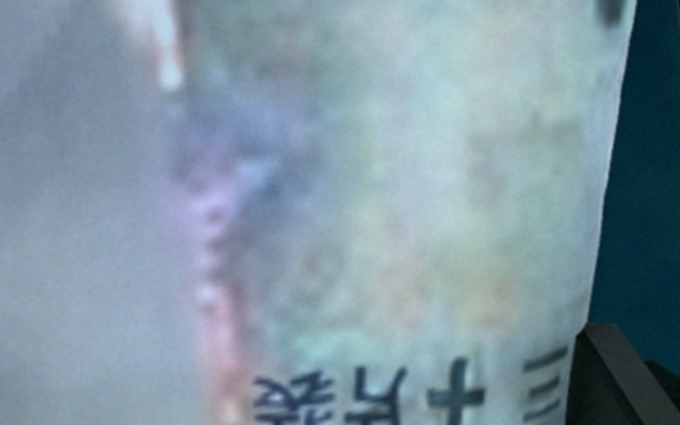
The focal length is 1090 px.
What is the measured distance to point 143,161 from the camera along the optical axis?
0.116 meters

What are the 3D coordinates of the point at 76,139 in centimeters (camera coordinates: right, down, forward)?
(-2.8, -0.8, 11.5)

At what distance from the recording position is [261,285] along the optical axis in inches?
4.80

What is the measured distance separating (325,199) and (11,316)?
1.49 inches

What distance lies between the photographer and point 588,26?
0.429ft

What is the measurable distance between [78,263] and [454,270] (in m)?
0.043

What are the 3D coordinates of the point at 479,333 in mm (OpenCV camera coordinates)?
(17, 15, 132)

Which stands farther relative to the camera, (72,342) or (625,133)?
(625,133)

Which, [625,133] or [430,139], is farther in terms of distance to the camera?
[625,133]

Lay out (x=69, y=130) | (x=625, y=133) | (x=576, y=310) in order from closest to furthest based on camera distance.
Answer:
(x=69, y=130)
(x=576, y=310)
(x=625, y=133)

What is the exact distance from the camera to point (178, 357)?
0.122 meters

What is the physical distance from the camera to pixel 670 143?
0.777 ft

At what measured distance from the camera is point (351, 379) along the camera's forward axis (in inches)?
5.01

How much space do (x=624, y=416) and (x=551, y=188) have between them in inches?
1.11

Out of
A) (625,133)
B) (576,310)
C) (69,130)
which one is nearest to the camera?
(69,130)

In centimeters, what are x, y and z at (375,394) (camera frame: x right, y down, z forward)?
(0.4, 2.1, 12.9)

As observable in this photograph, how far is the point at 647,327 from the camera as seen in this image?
24.6cm

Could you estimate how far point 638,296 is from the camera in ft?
0.801

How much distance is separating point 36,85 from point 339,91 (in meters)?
0.033

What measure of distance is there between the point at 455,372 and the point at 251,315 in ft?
0.088

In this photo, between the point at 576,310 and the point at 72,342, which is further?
the point at 576,310

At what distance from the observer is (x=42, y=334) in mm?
121
